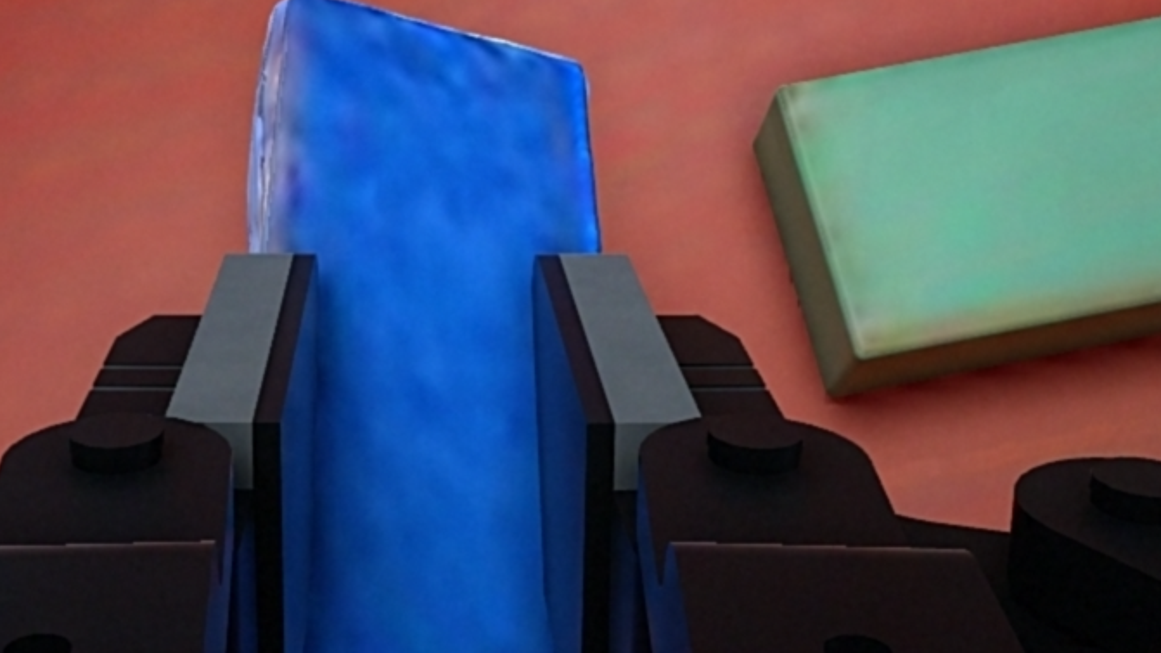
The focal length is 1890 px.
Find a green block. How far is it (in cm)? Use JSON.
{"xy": [995, 156], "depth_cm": 18.4}
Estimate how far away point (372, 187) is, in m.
0.15
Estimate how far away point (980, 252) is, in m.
0.18
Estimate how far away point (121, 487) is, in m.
0.10
